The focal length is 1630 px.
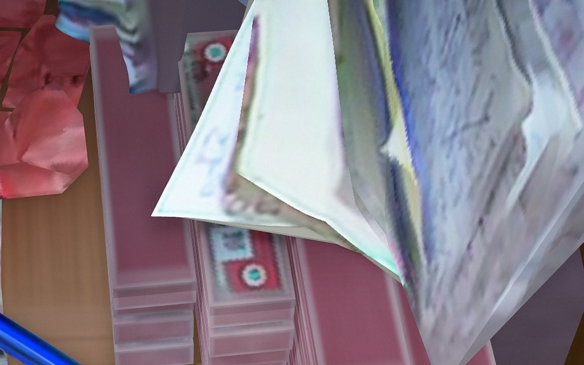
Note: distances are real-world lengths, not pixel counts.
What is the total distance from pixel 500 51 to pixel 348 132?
0.05 m

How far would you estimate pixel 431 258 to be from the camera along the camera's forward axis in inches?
15.64

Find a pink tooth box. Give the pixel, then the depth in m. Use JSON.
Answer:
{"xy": [141, 162], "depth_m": 0.451}

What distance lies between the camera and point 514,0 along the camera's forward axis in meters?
0.41

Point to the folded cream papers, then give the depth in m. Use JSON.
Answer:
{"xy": [324, 117], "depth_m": 0.431}

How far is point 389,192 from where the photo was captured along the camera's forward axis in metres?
0.41

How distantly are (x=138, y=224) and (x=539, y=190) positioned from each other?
11.4 cm

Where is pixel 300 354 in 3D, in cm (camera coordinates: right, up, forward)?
(0.2, -4.5, 42.7)

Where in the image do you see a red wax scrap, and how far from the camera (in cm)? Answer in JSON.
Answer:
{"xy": [53, 145], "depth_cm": 49.0}

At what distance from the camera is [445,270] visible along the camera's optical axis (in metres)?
0.39

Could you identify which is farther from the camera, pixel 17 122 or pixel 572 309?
pixel 17 122

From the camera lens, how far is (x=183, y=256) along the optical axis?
0.43 metres

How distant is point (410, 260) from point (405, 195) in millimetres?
18

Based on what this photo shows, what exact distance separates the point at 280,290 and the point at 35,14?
0.17 metres

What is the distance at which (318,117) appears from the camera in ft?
1.42

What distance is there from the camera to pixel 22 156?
482 millimetres

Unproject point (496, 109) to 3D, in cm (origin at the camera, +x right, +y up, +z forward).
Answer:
(5.0, 1.8, 40.0)

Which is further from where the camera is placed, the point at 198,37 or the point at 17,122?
the point at 17,122

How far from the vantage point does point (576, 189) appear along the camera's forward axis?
14.69 inches

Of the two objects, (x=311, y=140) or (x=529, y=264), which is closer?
(x=529, y=264)
